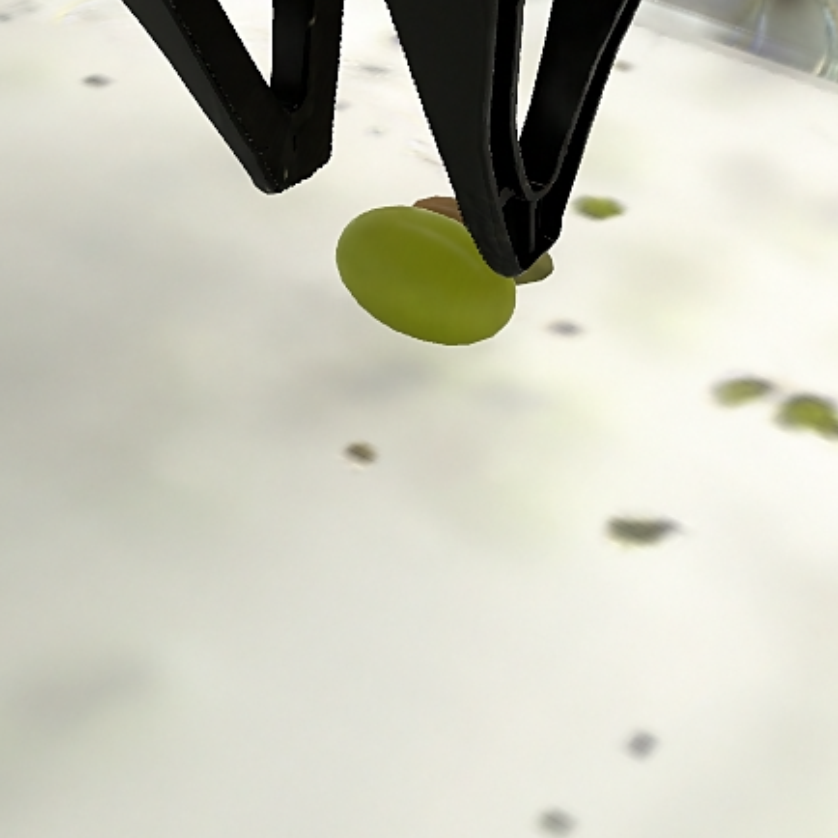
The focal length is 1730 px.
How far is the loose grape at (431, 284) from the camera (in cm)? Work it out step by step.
Real span ≈ 2.9 cm
Edge pixels: (361, 214), (486, 339)
Span in pixels = sqrt((486 - 361)^2 + (339 - 214)^2) = 177 px
Distance = focal length * real span / span in pixels = 1730 * 2.9 / 177 = 28.3 cm
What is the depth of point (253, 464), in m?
0.254
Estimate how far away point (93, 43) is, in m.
0.352
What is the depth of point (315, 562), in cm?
23.9
